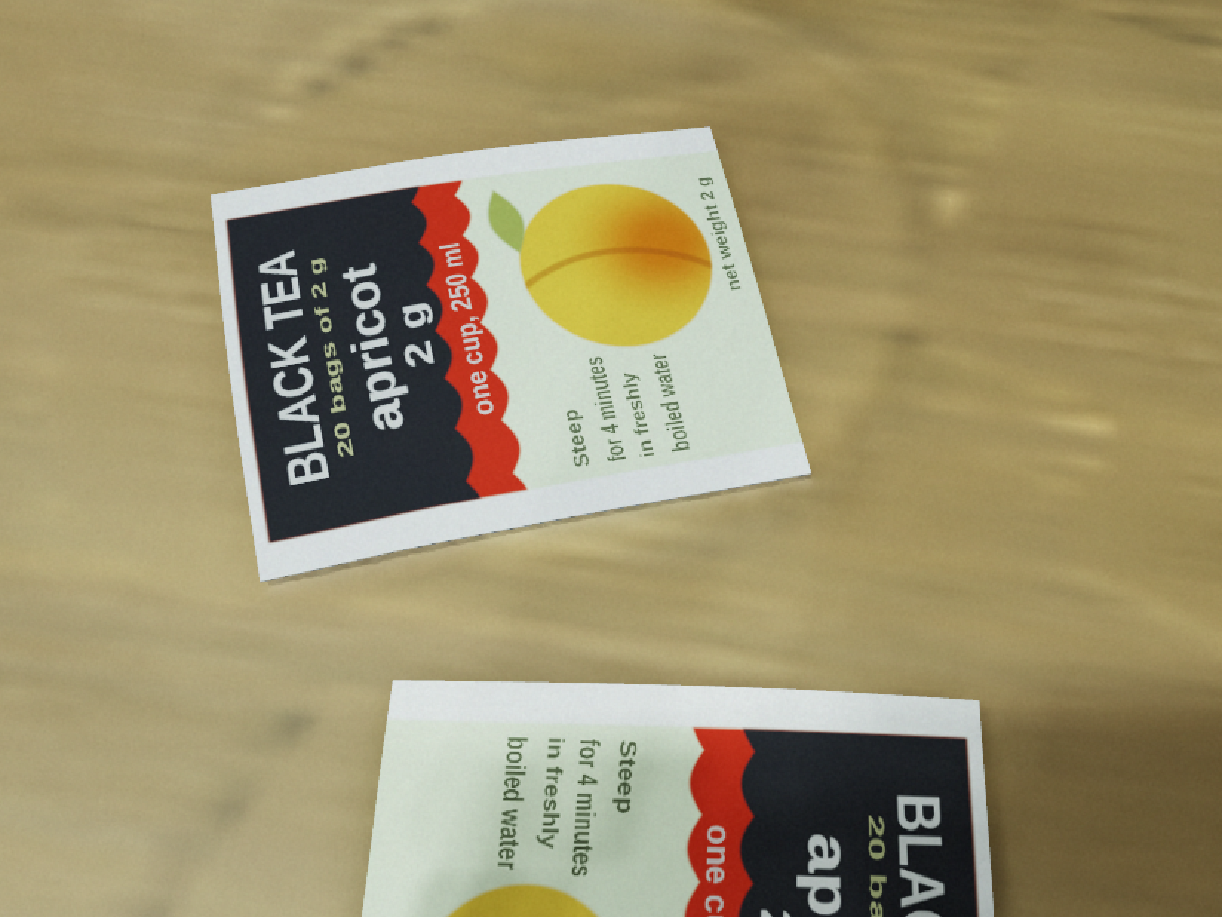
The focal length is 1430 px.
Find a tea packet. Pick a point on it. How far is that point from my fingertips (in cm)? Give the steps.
Where the fingertips would meet: pixel (573, 756), depth ≈ 7.9 cm
Tea packet: pixel (625, 291), depth ≈ 17.9 cm
Forward = object depth - fingertip depth = 17.9 - 7.9 = 10.0 cm
Right of the fingertips ≈ -0.4 cm
Down from the fingertips ≈ -4.5 cm
Distance = sqrt(forward^2 + right^2 + down^2) = sqrt(10.0^2 + (-0.4)^2 + (-4.5)^2) = 11.0 cm
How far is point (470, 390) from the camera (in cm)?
17.1
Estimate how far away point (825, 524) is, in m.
0.17
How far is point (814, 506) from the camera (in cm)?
16.8
